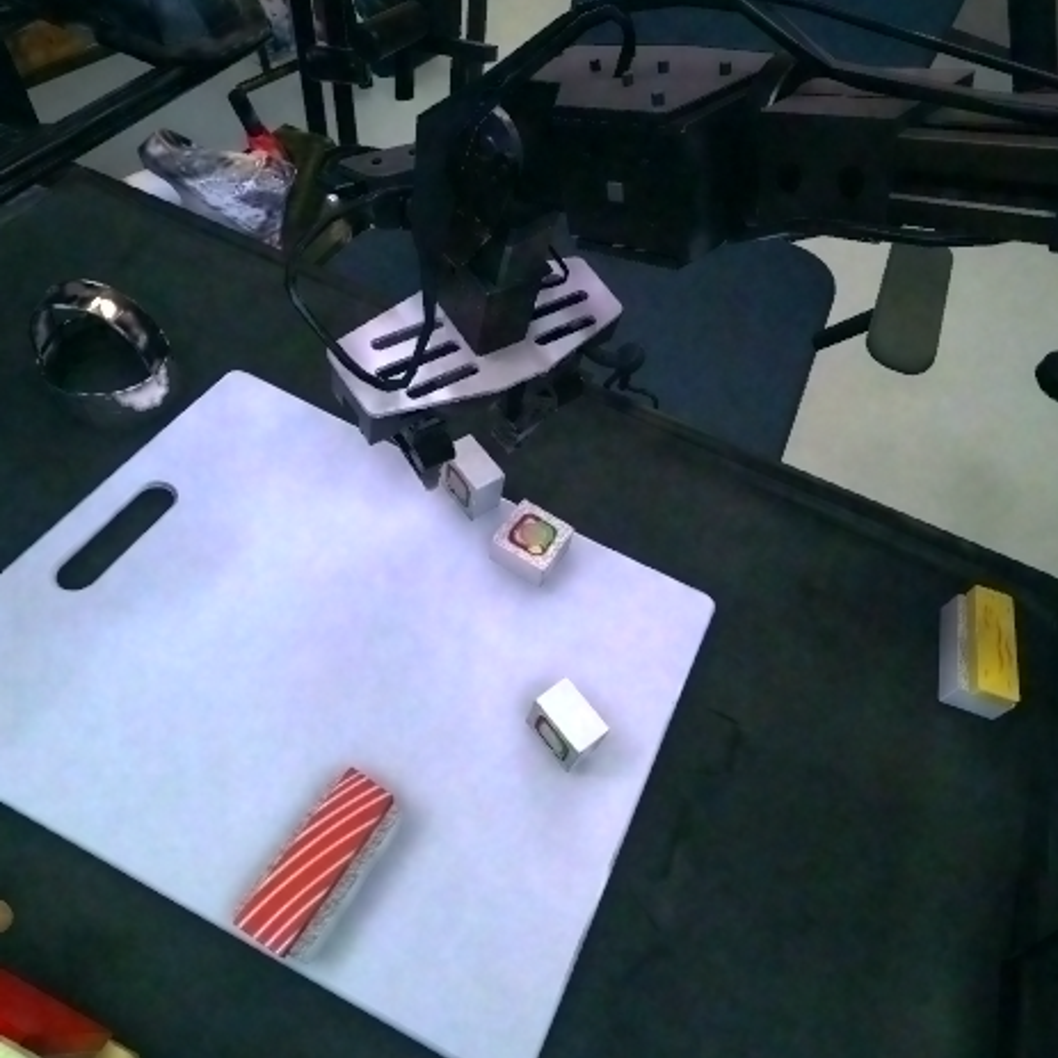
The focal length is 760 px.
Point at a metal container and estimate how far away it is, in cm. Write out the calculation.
Location: (126, 321)
Edges: (48, 386), (155, 322)
Span in pixels = sqrt((155 - 48)**2 + (386 - 322)**2) = 125 px
Real span ~ 7.1 cm
Depth = focal length * real span / span in pixels = 760 * 7.1 / 125 = 43.2 cm
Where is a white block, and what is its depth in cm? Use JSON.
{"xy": [382, 839], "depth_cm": 34.9}
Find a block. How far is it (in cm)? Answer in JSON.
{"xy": [954, 654], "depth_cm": 47.3}
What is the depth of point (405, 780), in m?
0.386
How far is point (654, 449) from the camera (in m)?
0.546
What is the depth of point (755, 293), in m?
0.940
